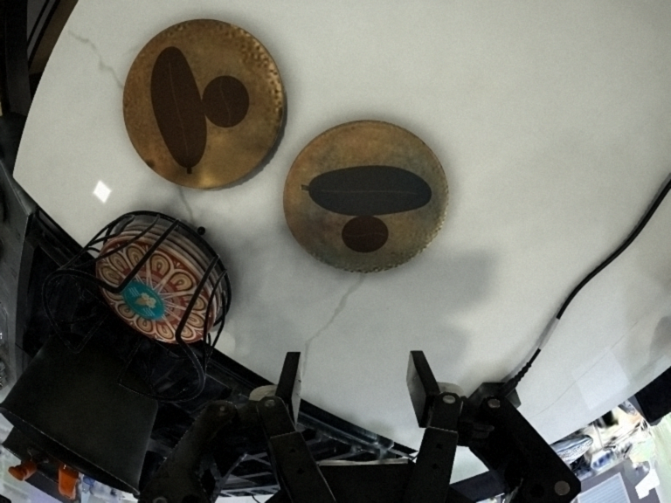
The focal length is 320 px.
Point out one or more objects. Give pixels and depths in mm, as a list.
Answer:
- black cable [551,329]: 250 mm
- black pot [69,384]: 190 mm
- black wire basket [116,290]: 132 mm
- black stove grate [27,262]: 193 mm

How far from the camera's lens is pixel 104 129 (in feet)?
0.53

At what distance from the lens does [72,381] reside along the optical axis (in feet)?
0.64

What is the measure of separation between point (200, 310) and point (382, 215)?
13.9cm

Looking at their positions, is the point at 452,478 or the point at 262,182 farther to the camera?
the point at 452,478

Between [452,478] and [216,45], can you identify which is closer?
[216,45]

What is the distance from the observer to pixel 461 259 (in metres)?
0.22

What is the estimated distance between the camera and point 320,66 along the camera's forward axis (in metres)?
0.15

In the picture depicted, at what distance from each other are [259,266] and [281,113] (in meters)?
0.11

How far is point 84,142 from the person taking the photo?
0.17 m

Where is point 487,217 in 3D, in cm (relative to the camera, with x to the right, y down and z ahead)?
(10.2, -2.3, 19.8)

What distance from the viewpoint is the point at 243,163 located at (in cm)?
17.0

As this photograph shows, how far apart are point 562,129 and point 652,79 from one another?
0.345ft

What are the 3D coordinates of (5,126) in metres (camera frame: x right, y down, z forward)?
(-0.336, -0.128, 0.182)

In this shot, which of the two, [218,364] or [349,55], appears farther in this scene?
[218,364]

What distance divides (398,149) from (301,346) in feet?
0.61

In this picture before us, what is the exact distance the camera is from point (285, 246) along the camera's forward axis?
213 mm

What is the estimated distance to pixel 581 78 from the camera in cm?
13.9
